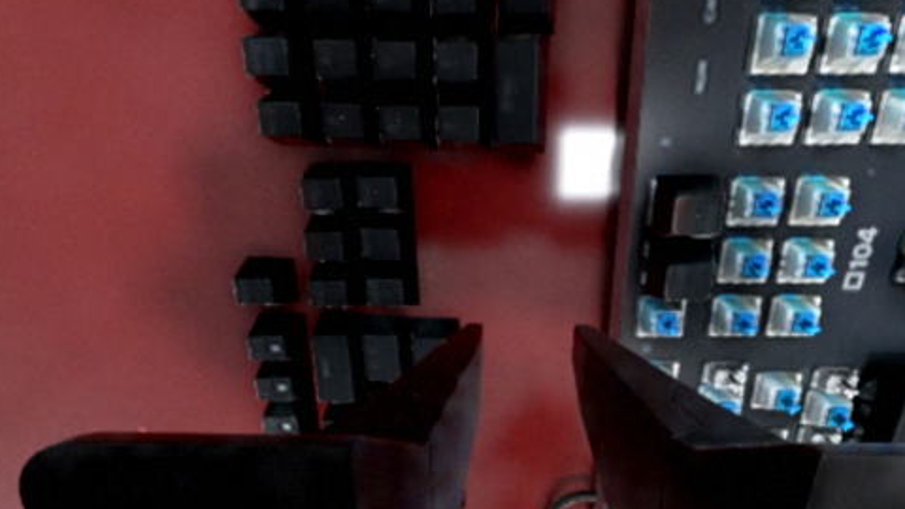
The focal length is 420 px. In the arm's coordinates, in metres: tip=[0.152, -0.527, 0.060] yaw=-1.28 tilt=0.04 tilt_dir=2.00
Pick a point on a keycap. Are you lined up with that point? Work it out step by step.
Keycap: pixel (295, 115)
Going straight down, the gripper lands at: (526, 273)
Offset right in the image ≈ -0.074 m
Offset up in the image ≈ 0.056 m
Image right, in the arm's axes = (cos(yaw), sin(yaw)) = (cos(-1.28), sin(-1.28)) = (0.287, -0.958)
Image up, in the arm's axes = (-sin(yaw), cos(yaw)) = (0.958, 0.287)
Move = offset right × image right + offset up × image up = -0.074 × (0.287, -0.958) + 0.056 × (0.958, 0.287) = (0.032, 0.087) m
Goal = tip + move = (0.152, -0.527) + (0.032, 0.087) = (0.184, -0.440) m
Length of the move = √(0.032² + 0.087²) = 0.093 m
Lined up (within 0.02 m)? 0.093 ≥ 0.02, so no
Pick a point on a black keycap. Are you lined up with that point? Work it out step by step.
Black keycap: pixel (270, 274)
Going straight down, the gripper lands at: (526, 273)
Offset right in the image ≈ -0.093 m
Offset up in the image ≈ 0.001 m
Image right, in the arm's axes = (cos(yaw), sin(yaw)) = (cos(-1.28), sin(-1.28)) = (0.287, -0.958)
Image up, in the arm's axes = (-sin(yaw), cos(yaw)) = (0.958, 0.287)
Move = offset right × image right + offset up × image up = -0.093 × (0.287, -0.958) + 0.001 × (0.958, 0.287) = (-0.026, 0.089) m
Goal = tip + move = (0.152, -0.527) + (-0.026, 0.089) = (0.126, -0.438) m
Length of the move = √((-0.026)² + 0.089²) = 0.093 m
Lined up (within 0.02 m)? 0.093 ≥ 0.02, so no
